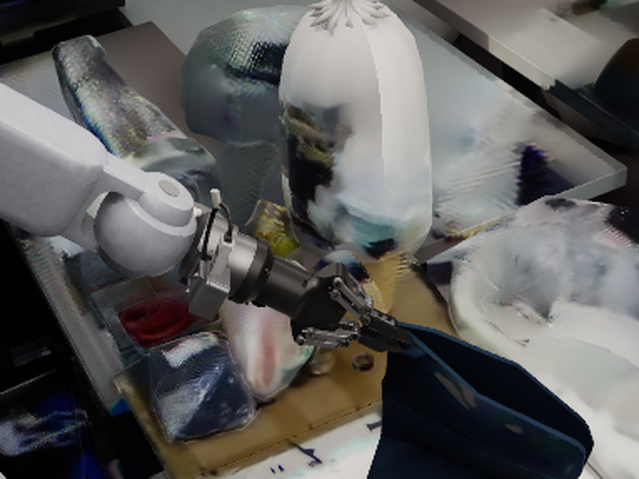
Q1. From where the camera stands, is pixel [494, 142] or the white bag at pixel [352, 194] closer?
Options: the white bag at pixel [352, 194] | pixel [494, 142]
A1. the white bag at pixel [352, 194]

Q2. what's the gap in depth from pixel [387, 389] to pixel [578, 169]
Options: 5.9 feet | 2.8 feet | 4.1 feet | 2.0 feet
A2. 2.8 feet

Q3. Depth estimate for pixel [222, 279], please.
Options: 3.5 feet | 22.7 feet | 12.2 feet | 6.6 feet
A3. 3.5 feet

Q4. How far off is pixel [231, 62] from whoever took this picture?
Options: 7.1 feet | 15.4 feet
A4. 7.1 feet

